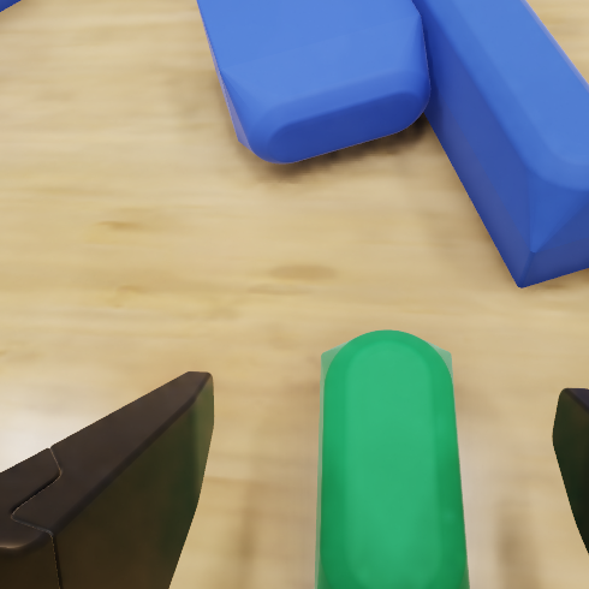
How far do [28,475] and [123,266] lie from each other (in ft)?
0.458

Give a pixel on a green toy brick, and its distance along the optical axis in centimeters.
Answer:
[399, 406], 12.9 centimeters

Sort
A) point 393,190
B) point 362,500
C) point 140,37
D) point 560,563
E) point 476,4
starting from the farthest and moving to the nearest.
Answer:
point 140,37 > point 393,190 > point 476,4 > point 560,563 > point 362,500

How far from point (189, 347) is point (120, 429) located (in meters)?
0.105

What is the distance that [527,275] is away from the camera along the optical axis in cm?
17.8

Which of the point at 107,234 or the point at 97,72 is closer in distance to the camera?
the point at 107,234

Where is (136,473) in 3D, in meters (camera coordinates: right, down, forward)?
(-0.018, 0.020, 0.075)

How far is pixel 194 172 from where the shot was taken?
0.219m

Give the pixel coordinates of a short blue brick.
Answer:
(356, 76)

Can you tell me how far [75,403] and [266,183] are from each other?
90 millimetres

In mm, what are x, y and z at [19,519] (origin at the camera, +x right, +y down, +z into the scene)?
(-25, 21, 60)

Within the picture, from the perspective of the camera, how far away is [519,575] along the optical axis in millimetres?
148

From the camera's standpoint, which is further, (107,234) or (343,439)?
(107,234)

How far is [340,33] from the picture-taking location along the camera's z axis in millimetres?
197

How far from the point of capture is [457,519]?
0.121 m

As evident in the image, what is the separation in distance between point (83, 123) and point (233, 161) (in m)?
0.061

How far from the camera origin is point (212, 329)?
188 millimetres

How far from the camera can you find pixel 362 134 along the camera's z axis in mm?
203

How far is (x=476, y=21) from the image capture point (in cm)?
18.2
